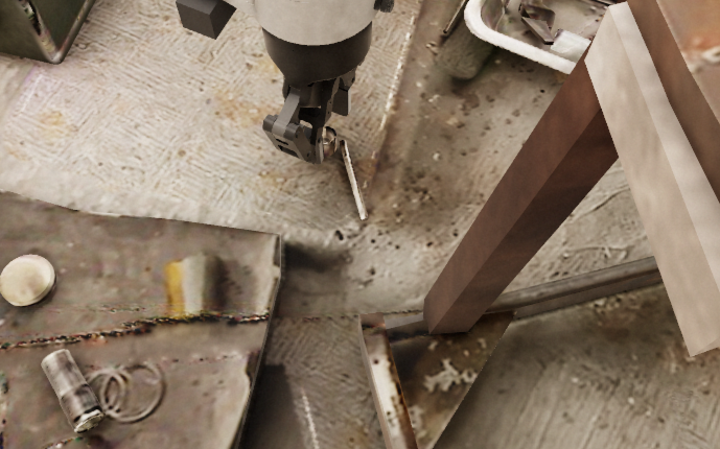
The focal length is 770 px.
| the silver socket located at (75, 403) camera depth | 0.54 m |
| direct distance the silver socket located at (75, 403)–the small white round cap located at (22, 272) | 0.12 m |
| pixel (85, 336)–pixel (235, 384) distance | 0.12 m |
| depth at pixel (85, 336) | 0.58 m |
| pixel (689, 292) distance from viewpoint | 0.23 m |
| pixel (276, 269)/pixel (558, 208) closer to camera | Pixel (558, 208) |
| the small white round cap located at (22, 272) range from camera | 0.59 m |
